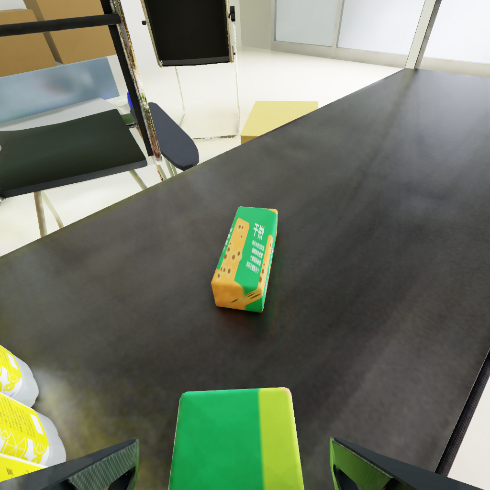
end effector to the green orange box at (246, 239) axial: 17 centimetres.
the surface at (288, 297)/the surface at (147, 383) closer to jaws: The surface at (147, 383).
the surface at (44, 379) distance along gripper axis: 13 centimetres.
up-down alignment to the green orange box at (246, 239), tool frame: 12 centimetres up.
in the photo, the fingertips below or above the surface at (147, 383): Below.
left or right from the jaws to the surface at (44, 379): Left.
